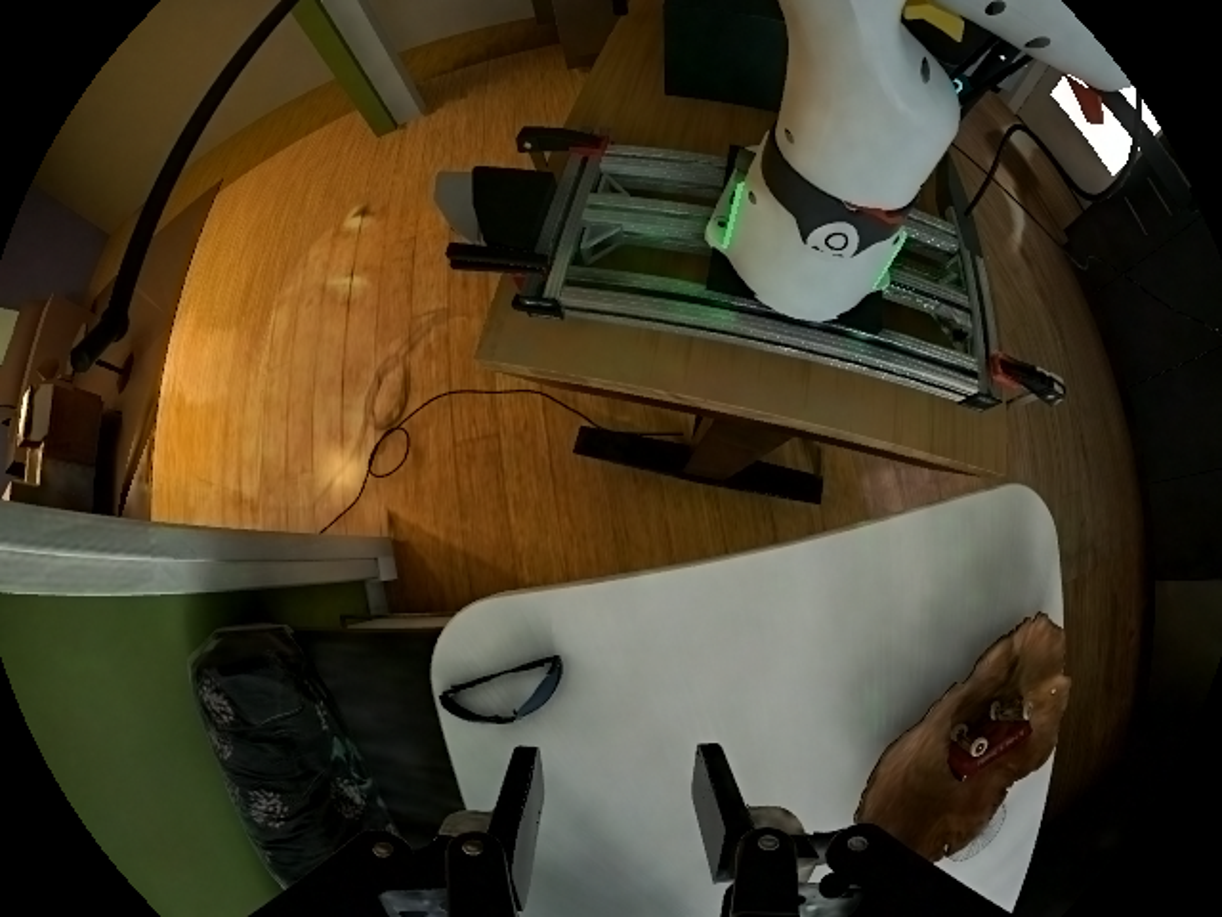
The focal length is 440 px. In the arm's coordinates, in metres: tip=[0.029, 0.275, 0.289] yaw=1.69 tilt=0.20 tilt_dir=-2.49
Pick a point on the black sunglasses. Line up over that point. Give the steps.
Black sunglasses: at (547, 692)
Going straight down, the gripper lands at: (646, 611)
Offset right in the image ≈ -0.090 m
Offset up in the image ≈ -0.077 m
Image right, in the arm's axes = (cos(yaw), sin(yaw)) = (cos(1.69), sin(1.69)) = (-0.119, 0.993)
Image up, in the arm's axes = (-sin(yaw), cos(yaw)) = (-0.993, -0.119)
Move = offset right · image right + offset up · image up = -0.090 · (-0.119, 0.993) + (-0.077) · (-0.993, -0.119) = (0.087, -0.080) m
Goal = tip + move = (0.029, 0.275) + (0.087, -0.080) = (0.116, 0.195) m
Length of the move = √(0.087² + (-0.080)²) = 0.118 m
Lined up already (within 0.02 m)? 0.118 ≥ 0.02, so no
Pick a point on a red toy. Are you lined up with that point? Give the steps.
Red toy: at (976, 755)
Going straight down, the gripper lands at: (646, 611)
Offset right in the image ≈ 0.342 m
Offset up in the image ≈ -0.177 m
Image right, in the arm's axes = (cos(yaw), sin(yaw)) = (cos(1.69), sin(1.69)) = (-0.119, 0.993)
Image up, in the arm's axes = (-sin(yaw), cos(yaw)) = (-0.993, -0.119)
Move = offset right · image right + offset up · image up = 0.342 · (-0.119, 0.993) + (-0.177) · (-0.993, -0.119) = (0.135, 0.361) m
Goal = tip + move = (0.029, 0.275) + (0.135, 0.361) = (0.164, 0.636) m
Length of the move = √(0.135² + 0.361²) = 0.385 m
Lined up (within 0.02 m)? 0.385 ≥ 0.02, so no
